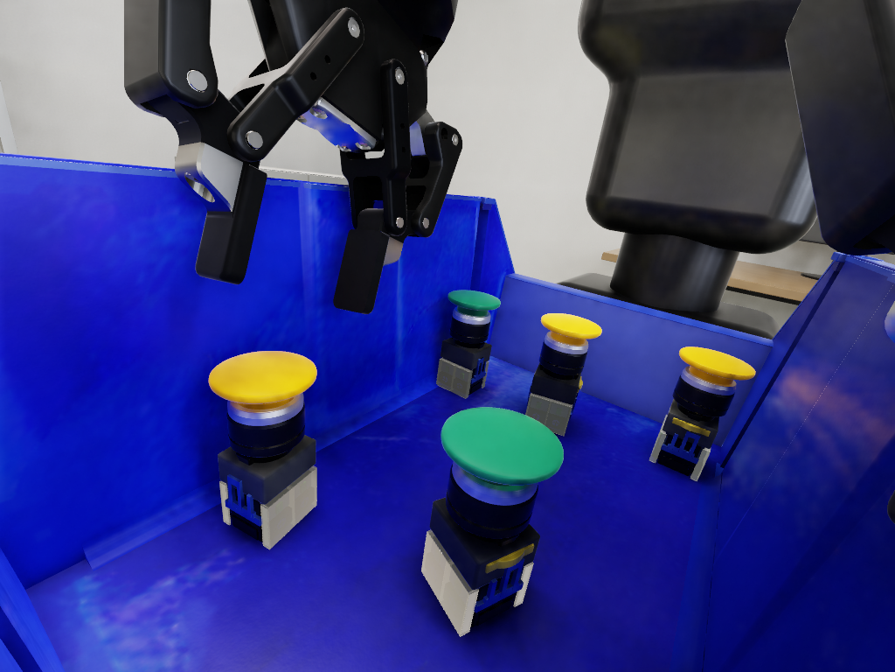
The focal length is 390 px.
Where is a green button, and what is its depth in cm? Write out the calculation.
Position in the image: (484, 581)
Endpoints: (476, 625), (507, 409)
Apparent size = √((507 - 476)² + (625 - 409)²) = 218 px
Actual size ≈ 8.1 cm
Depth = focal length × actual size / apparent size = 390 × 8.1 / 218 = 14.5 cm
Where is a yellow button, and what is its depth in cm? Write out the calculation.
Position in the image: (260, 441)
Endpoints: (263, 351), (263, 541)
Apparent size = 541 - 351 = 190 px
Actual size ≈ 8.1 cm
Depth = focal length × actual size / apparent size = 390 × 8.1 / 190 = 16.6 cm
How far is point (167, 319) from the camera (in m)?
0.157
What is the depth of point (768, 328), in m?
0.417
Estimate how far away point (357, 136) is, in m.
0.158
